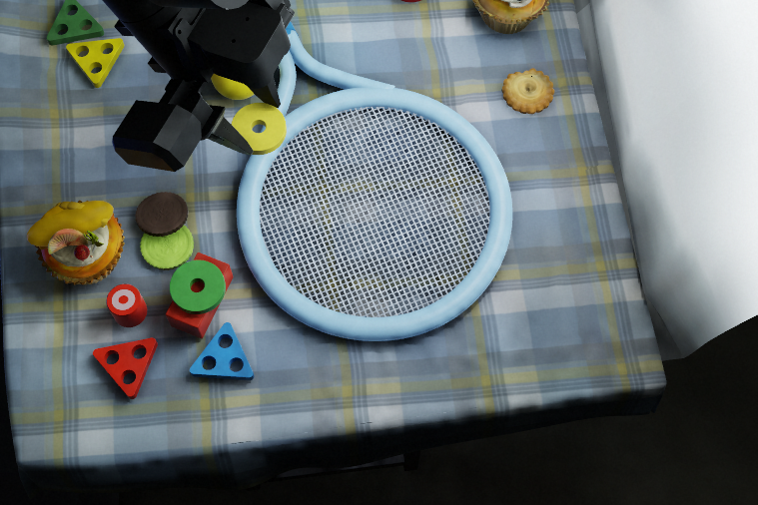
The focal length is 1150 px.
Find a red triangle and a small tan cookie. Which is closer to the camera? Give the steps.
Red triangle: at (127, 354), depth ≈ 92.2 cm
Small tan cookie: at (522, 88), depth ≈ 102.2 cm
Compare the depths: 92.2 < 102.2
Answer: red triangle
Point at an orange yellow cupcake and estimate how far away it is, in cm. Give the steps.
Location: (62, 232)
Edges: (41, 263), (117, 219)
Size in the image = √((117 - 41)² + (263 - 219)²) = 88 px
Real size ≈ 6.9 cm
Distance = focal length · real size / size in the image = 1150 · 6.9 / 88 = 90.2 cm
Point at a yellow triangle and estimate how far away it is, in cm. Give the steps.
Location: (96, 59)
Edges: (80, 68), (119, 38)
Size in the image = √((119 - 80)² + (68 - 38)²) = 49 px
Real size ≈ 4.6 cm
Distance = focal length · real size / size in the image = 1150 · 4.6 / 49 = 108.0 cm
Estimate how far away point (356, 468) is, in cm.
158.7
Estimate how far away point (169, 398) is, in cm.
91.7
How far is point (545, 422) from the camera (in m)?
0.96
